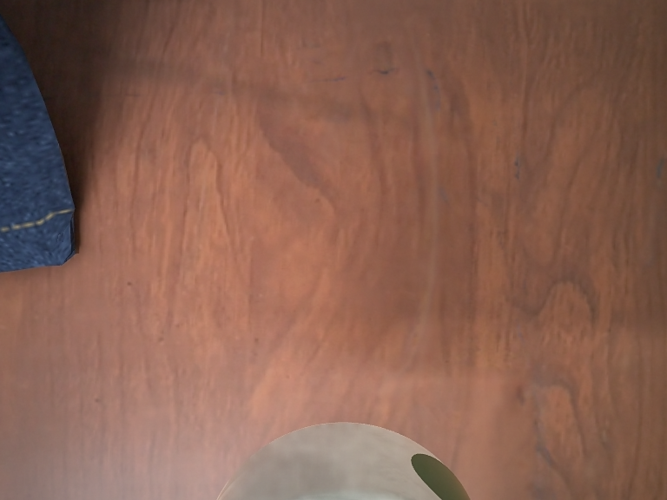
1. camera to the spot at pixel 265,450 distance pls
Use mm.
Around 94 mm
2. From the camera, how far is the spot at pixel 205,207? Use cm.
Around 16.8 cm
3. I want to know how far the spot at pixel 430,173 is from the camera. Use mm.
Around 167 mm
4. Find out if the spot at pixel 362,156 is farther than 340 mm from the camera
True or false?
False
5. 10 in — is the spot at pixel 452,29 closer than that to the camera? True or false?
True
